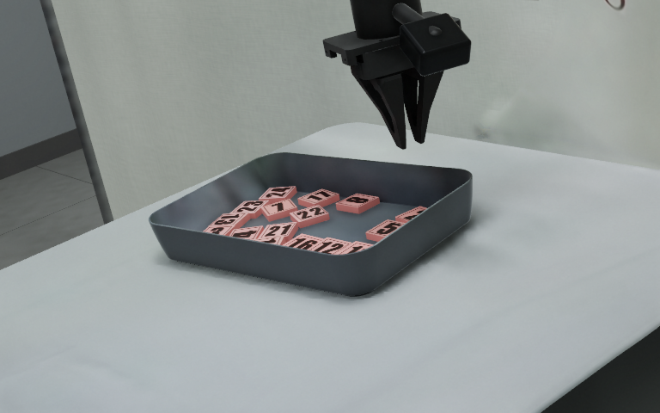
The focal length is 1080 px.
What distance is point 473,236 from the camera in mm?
929

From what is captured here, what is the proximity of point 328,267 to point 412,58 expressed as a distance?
0.175 meters

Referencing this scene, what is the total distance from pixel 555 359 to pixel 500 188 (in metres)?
0.323

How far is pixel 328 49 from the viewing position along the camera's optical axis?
0.900 m

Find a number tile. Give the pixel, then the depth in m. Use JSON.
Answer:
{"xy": [225, 221], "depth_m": 1.042}

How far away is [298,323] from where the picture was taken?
0.838 m

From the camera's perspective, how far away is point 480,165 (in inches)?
42.71

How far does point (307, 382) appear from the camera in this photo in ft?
2.471

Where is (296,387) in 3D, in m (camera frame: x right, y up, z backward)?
(-0.023, -0.125, -0.749)

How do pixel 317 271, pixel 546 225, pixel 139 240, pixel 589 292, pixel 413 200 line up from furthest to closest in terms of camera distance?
1. pixel 139 240
2. pixel 413 200
3. pixel 546 225
4. pixel 317 271
5. pixel 589 292

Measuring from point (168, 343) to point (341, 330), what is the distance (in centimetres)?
14.0

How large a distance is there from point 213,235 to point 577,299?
31.8cm

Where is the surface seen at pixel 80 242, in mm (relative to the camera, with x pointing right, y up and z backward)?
(-254, -36, -1101)

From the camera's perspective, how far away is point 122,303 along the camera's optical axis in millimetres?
939

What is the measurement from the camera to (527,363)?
72.1 cm

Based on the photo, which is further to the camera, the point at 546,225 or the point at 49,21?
the point at 49,21

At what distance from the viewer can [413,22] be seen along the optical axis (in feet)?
2.688

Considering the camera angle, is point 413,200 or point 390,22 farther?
point 413,200
